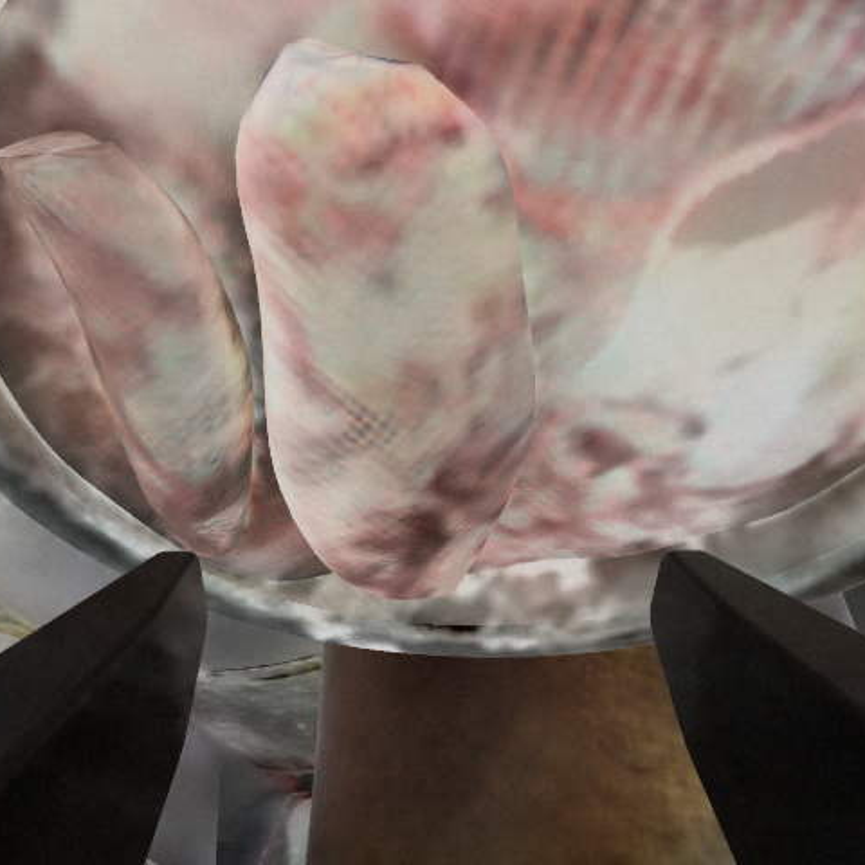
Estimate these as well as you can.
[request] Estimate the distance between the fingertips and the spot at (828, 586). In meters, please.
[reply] Approx. 0.098 m.
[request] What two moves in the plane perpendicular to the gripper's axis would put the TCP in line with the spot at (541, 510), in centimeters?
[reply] Right: 2.5 cm, down: 3.3 cm.
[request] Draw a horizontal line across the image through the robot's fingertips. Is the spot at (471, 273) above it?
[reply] Yes.
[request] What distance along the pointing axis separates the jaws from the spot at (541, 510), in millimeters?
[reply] Approx. 55 mm.
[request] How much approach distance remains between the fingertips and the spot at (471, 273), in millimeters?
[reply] Approx. 28 mm.
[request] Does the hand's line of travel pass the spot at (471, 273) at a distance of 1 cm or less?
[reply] No.
